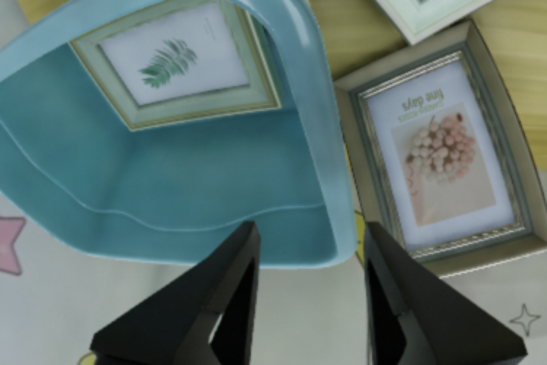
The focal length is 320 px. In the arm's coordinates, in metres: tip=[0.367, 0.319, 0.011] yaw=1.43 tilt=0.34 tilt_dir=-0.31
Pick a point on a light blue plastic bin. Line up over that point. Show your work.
Light blue plastic bin: pixel (19, 120)
Going straight down, the gripper lands at: (316, 170)
Error right in the picture ≈ -0.287 m
Error up in the picture ≈ -0.021 m, after correcting for the viewing angle (in raw pixels, the point is above the landing spot)
Picture right, in the arm's axes = (cos(yaw), sin(yaw)) = (cos(1.43), sin(1.43)) = (0.140, 0.990)
Picture up, in the arm's axes = (-sin(yaw), cos(yaw)) = (-0.990, 0.140)
Move = error right × picture right + error up × picture up = -0.287 × (0.140, 0.990) + (-0.021) × (-0.990, 0.140) = (-0.019, -0.287) m
Goal = tip + move = (0.367, 0.319) + (-0.019, -0.287) = (0.348, 0.032) m
Length of the move = √((-0.019)² + (-0.287)²) = 0.288 m
Lined up to begin with (within 0.02 m)? 0.288 ≥ 0.02, so no
